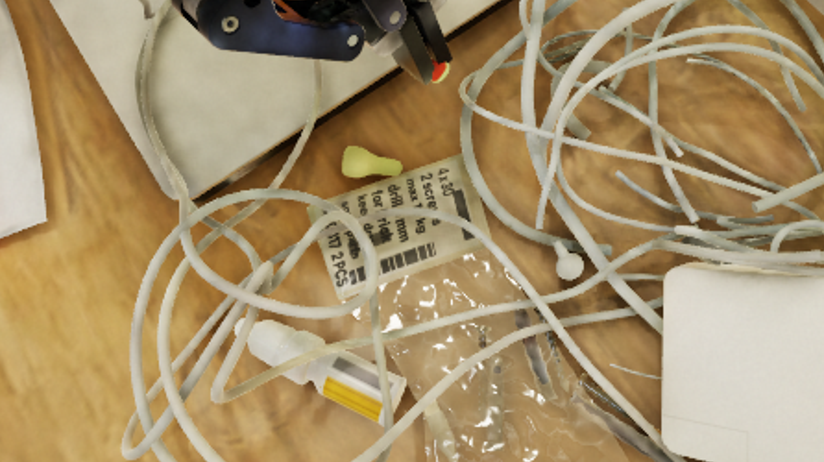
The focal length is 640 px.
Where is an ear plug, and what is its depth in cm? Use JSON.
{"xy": [359, 163], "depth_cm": 29.7}
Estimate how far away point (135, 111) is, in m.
0.312
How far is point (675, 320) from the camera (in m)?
0.242
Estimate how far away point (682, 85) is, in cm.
31.4
